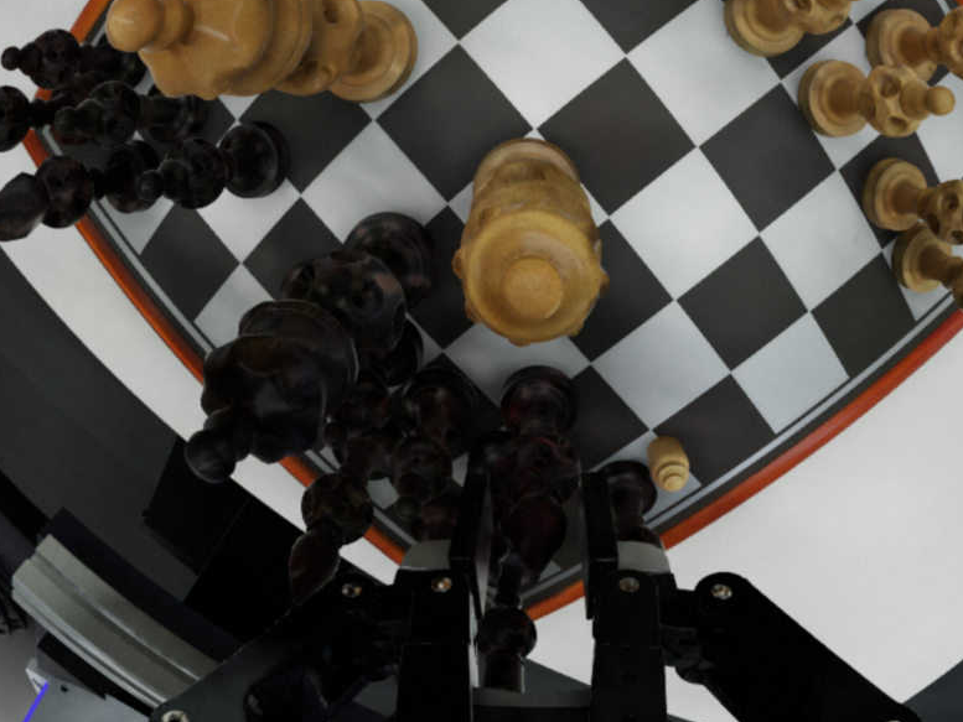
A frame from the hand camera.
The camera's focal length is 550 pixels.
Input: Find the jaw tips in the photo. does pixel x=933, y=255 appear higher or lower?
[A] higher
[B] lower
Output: A
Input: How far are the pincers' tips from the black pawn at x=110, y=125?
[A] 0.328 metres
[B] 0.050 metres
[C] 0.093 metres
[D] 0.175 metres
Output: D
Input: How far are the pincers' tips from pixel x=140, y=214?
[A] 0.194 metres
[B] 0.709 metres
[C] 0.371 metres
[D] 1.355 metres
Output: A
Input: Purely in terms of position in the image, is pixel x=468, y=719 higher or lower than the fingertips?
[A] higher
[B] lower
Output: B
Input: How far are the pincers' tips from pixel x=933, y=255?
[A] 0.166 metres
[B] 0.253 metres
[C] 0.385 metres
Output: A
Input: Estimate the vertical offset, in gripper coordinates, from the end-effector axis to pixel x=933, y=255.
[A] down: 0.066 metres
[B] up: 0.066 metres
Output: B
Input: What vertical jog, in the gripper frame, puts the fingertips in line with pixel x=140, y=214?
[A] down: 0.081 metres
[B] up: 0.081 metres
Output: B
